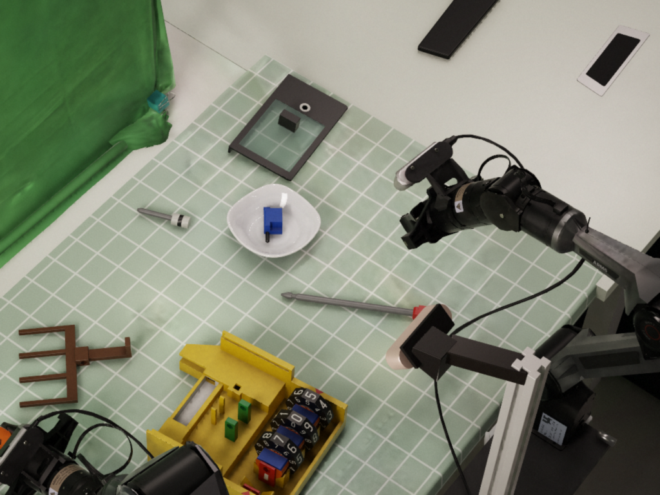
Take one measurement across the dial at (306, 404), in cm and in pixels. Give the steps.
Real size ≈ 6.4 cm
Endpoints: (291, 394), (331, 420)
Apparent size = √((331 - 291)² + (420 - 394)²) = 48 px
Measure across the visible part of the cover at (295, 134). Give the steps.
Real size ≈ 11.3 cm
Endpoints: (260, 107), (315, 150)
Apparent size = √((315 - 260)² + (150 - 107)²) = 70 px
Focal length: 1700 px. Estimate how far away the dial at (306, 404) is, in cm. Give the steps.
Distance from the camera = focal length · real size / apparent size = 1700 · 6.4 / 48 = 226.7 cm
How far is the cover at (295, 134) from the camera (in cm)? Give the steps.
Distance from the camera = focal length · real size / apparent size = 1700 · 11.3 / 70 = 274.4 cm
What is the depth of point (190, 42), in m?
2.754
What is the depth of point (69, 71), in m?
2.390
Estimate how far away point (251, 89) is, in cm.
269.7
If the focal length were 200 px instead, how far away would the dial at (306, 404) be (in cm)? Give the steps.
Distance from the camera = focal length · real size / apparent size = 200 · 6.4 / 48 = 26.7 cm
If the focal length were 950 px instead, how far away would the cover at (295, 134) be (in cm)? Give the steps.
Distance from the camera = focal length · real size / apparent size = 950 · 11.3 / 70 = 153.4 cm
